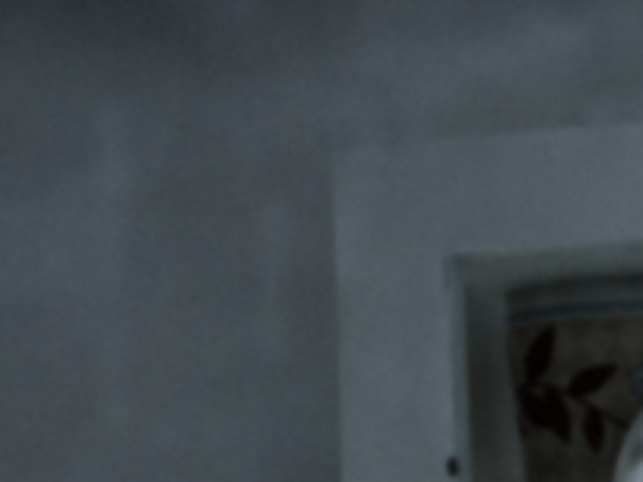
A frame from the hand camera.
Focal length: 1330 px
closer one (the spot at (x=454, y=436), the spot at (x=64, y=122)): spot at (x=454, y=436)
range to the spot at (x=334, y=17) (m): 0.833
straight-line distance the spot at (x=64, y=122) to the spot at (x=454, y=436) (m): 0.523
